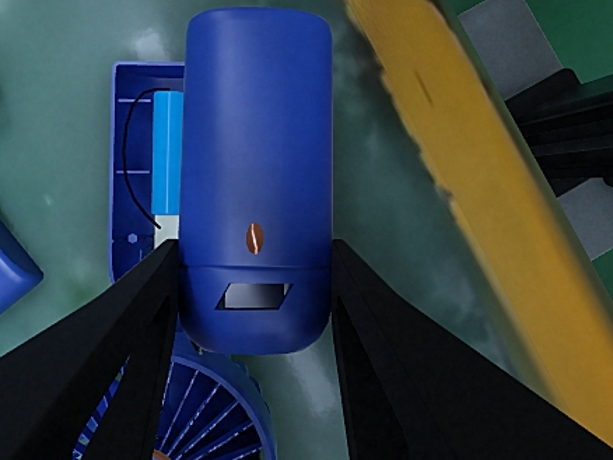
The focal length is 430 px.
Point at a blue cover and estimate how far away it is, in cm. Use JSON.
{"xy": [256, 171], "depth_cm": 10.9}
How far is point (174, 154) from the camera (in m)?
0.165
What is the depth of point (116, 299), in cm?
7.9
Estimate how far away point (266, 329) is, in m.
0.105
